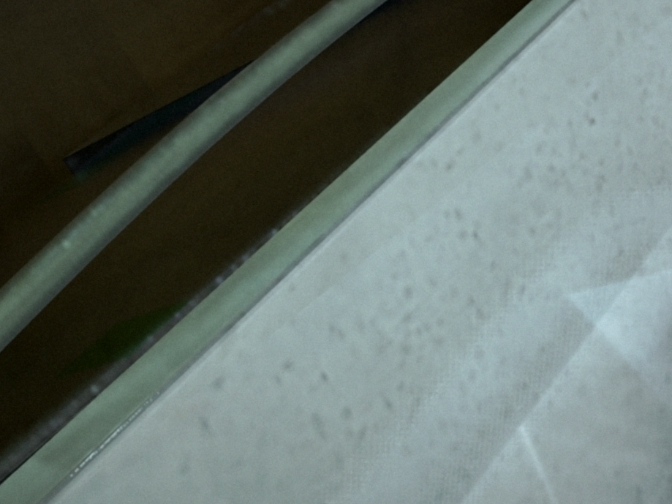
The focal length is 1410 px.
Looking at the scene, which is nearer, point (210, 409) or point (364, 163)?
point (210, 409)

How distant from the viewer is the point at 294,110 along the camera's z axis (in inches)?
27.64

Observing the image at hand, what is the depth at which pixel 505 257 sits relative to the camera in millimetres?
414

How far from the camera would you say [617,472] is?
0.426m

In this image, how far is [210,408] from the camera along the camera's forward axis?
1.099ft

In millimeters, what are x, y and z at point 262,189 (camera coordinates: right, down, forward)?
(-28, -23, 532)

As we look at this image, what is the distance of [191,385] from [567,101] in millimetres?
177

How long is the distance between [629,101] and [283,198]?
0.121 m

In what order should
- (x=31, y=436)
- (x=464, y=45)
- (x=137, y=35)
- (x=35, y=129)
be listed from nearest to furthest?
(x=31, y=436), (x=464, y=45), (x=35, y=129), (x=137, y=35)

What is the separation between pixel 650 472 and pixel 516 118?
117 millimetres

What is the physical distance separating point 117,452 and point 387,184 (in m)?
0.115

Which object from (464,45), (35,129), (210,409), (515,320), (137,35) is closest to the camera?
(210,409)

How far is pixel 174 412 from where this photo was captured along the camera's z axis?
328mm

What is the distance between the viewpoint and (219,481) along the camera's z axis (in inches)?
13.09

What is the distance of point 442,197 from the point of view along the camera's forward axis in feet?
1.318

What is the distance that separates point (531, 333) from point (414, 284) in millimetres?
47

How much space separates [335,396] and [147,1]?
1.202 metres

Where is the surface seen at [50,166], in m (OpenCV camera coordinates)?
(-0.280, -0.084, 1.387)

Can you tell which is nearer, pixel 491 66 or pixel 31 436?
pixel 31 436

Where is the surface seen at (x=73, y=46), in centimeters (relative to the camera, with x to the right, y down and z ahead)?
(-26.6, -20.8, 143.3)

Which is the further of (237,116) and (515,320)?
(237,116)

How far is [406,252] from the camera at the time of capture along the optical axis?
38.8 centimetres

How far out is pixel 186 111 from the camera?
1104 mm
